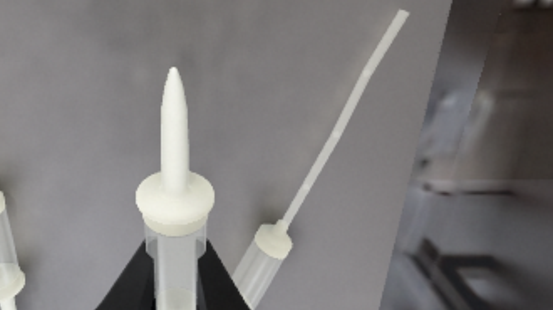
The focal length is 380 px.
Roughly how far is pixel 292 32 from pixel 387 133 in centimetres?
5.5

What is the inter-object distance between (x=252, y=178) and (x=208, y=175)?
1.8 cm

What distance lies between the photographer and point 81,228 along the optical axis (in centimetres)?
15.2

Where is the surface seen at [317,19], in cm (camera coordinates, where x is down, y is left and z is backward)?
(-4.6, -1.3, -12.9)

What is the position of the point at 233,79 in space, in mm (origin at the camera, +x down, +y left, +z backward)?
(-27, 15, -133)

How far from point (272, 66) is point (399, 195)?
7.8 cm

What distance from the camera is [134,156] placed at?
140mm

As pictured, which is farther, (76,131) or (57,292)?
(57,292)

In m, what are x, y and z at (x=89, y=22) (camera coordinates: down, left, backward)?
(-0.044, 0.061, -0.110)

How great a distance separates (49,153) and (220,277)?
0.093 metres

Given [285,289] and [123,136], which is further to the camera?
[285,289]

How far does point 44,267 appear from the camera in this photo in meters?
0.158

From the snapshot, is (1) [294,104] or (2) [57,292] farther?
(2) [57,292]

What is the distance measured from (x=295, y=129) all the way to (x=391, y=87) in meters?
0.036

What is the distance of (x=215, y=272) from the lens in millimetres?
83

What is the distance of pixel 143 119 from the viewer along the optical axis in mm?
133

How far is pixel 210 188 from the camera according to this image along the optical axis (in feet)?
0.285

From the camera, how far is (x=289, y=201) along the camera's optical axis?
0.166 m

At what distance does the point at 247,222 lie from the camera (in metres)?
0.167

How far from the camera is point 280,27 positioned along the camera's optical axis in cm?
12.7

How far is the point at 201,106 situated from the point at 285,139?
0.035m
